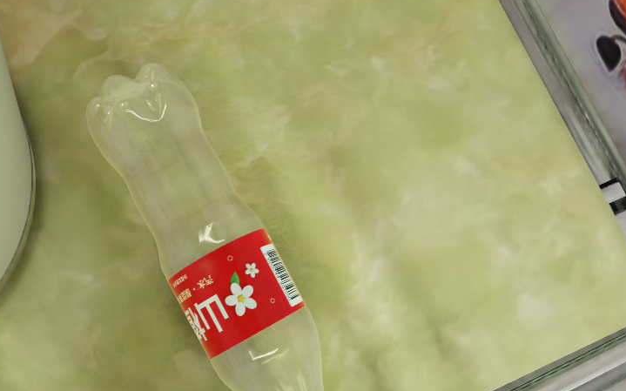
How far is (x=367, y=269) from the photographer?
0.457 metres

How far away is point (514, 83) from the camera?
1.673 ft

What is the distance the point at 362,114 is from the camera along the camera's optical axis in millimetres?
482

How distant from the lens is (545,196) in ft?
1.619

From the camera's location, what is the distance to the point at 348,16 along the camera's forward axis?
49.8 centimetres

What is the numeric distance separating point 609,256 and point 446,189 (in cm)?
11.2

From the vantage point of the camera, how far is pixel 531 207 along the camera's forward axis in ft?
1.606

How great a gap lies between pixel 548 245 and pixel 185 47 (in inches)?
10.24

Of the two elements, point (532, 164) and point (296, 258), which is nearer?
point (296, 258)

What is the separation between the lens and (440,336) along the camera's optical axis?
1.496 ft

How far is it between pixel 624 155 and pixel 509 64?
0.137 m

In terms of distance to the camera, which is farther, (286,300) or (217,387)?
(217,387)

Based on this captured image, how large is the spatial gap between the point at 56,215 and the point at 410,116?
0.228m

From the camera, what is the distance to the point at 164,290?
42.9 centimetres

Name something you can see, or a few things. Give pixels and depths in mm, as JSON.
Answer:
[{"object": "clear plastic bottle", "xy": [174, 202], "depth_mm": 389}]

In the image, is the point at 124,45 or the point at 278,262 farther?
the point at 124,45

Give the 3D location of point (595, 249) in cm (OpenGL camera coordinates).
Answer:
(17.8, -3.4, -49.1)

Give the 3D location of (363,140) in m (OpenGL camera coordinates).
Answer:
(0.032, 0.035, -0.477)
